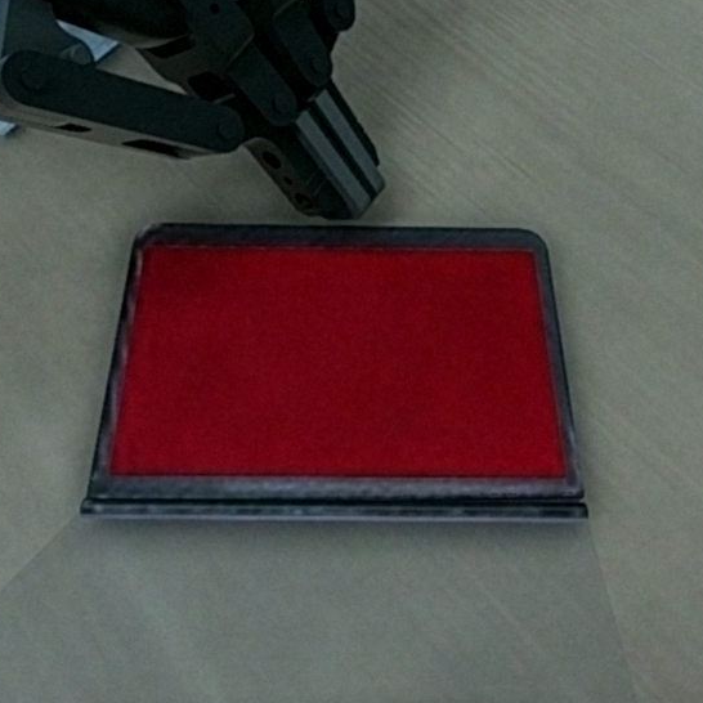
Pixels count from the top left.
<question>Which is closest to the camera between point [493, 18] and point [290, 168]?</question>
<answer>That's point [290, 168].</answer>
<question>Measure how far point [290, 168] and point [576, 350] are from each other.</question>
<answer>Best guess: 9.8 centimetres.</answer>
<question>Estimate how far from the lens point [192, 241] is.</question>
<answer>22.5 centimetres.</answer>
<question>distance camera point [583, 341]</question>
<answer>That's 22.3 centimetres.</answer>
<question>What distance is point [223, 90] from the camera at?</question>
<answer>Its depth is about 20.4 centimetres.</answer>
